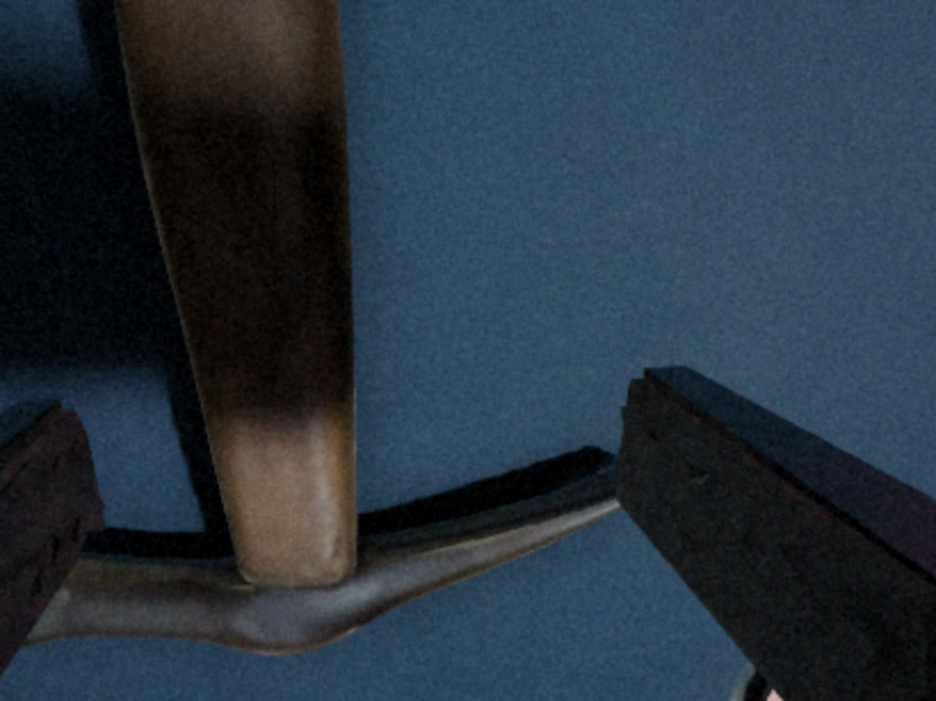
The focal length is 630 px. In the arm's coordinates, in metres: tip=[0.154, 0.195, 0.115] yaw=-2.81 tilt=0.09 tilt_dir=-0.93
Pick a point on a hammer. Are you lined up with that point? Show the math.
Hammer: pixel (222, 28)
Where the gripper would land: (367, 338)
Error right in the picture ≈ -0.018 m
Error up in the picture ≈ 0.052 m
Picture right, in the arm's axes = (cos(yaw), sin(yaw)) = (cos(-2.81), sin(-2.81)) = (-0.946, -0.326)
Picture up, in the arm's axes = (-sin(yaw), cos(yaw)) = (0.326, -0.946)
Move = error right * picture right + error up * picture up = -0.018 * (-0.946, -0.326) + 0.052 * (0.326, -0.946) = (0.034, -0.043) m
Target = tip + move = (0.154, 0.195) + (0.034, -0.043) = (0.188, 0.152) m
Distance to move = sqrt(0.034^2 + (-0.043)^2) = 0.055 m
Lined up (within 0.02 m)? 0.055 >= 0.02, so no
